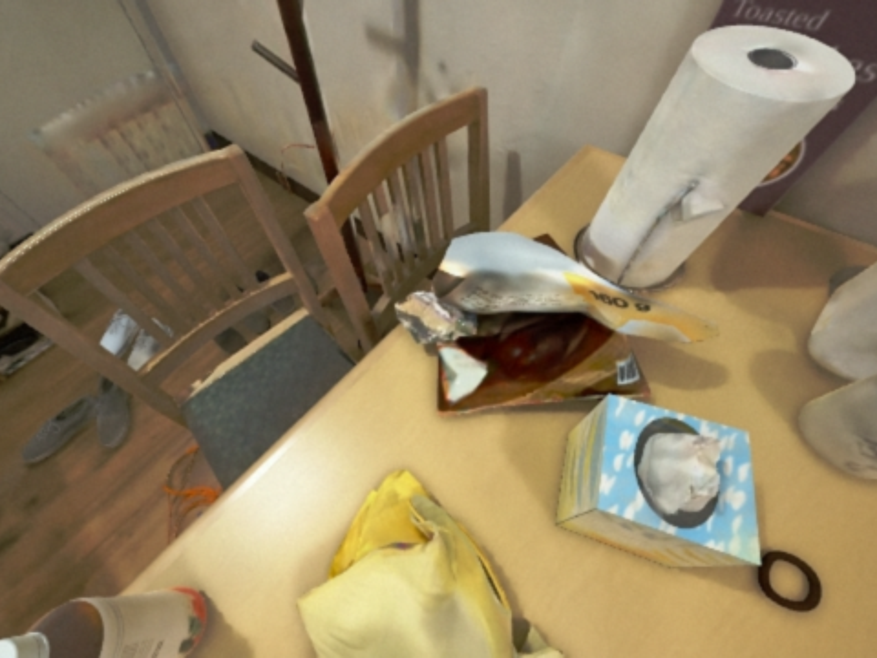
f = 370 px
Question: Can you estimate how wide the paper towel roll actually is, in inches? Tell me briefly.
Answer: roughly 5.5 in

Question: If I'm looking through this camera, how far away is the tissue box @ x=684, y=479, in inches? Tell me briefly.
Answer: Somewhere near 11.3 in.

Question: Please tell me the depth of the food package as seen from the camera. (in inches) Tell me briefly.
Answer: About 17.7 in.

